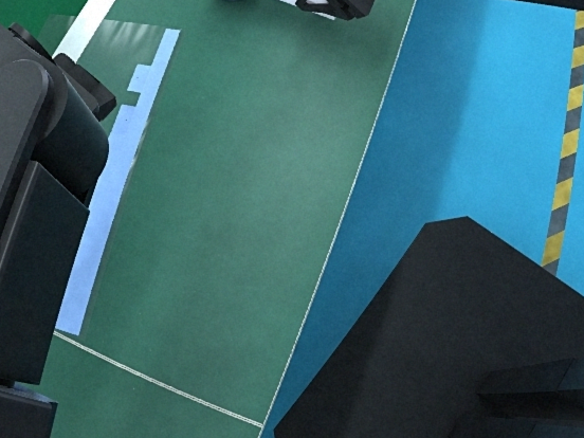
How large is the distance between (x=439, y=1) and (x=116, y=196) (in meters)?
1.259

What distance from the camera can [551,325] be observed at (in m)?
0.989

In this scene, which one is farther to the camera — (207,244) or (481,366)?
(481,366)

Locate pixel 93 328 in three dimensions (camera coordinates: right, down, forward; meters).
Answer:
(-0.213, 0.121, 0.570)

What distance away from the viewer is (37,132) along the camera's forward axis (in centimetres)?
24.1

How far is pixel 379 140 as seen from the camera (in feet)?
4.538

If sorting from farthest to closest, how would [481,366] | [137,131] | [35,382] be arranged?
[481,366] → [137,131] → [35,382]

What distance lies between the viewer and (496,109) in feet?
4.594

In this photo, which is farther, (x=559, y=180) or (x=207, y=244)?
(x=559, y=180)

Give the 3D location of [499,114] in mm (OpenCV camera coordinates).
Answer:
(554, -269, 1395)

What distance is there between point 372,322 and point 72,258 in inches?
31.15

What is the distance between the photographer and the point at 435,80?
143.1 centimetres

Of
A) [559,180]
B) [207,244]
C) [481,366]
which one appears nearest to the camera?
[207,244]

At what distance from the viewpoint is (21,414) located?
0.719ft

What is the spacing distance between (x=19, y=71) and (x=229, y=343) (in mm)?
381

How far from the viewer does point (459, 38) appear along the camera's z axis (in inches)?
57.95

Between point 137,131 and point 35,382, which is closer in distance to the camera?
point 35,382

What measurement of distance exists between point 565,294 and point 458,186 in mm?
425

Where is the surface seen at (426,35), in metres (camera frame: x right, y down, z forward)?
(0.382, -0.511, 1.477)

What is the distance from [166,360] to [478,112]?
1128mm

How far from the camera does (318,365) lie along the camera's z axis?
1222mm

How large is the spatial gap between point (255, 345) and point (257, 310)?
0.120 ft

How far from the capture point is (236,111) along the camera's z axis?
64.4 centimetres
